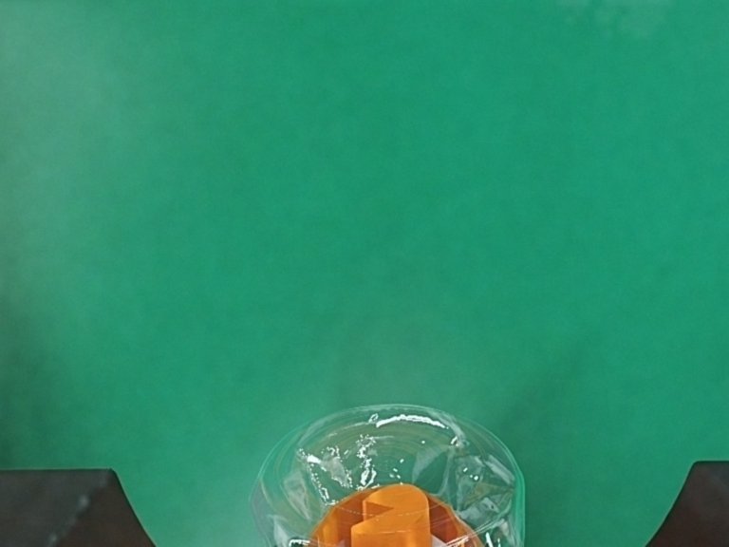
What's the distance from my viewpoint to pixel (36, 329)?
Options: 14.7 inches | 6.8 inches
6.8 inches
I'd like to know which is nearer the camera: pixel (548, 93) or pixel (592, 514).
Options: pixel (592, 514) | pixel (548, 93)
pixel (548, 93)
Estimate the distance that separates pixel (36, 329) and pixel (420, 294).
Options: 5.5 inches | 3.4 inches
5.5 inches
Distance of pixel (614, 304) from camera < 4 inches?
Options: No | Yes
No
Check if pixel (519, 445) is closer to camera than pixel (620, 0).
Options: No | Yes
No
Need depth of pixel (420, 294) from the camera.
Options: 6.4 inches | 4.0 inches
6.4 inches
How far are pixel (548, 93) and pixel (519, 445) from each other?
Options: 0.9 inches | 2.8 inches | 4.7 inches | 1.6 inches
4.7 inches
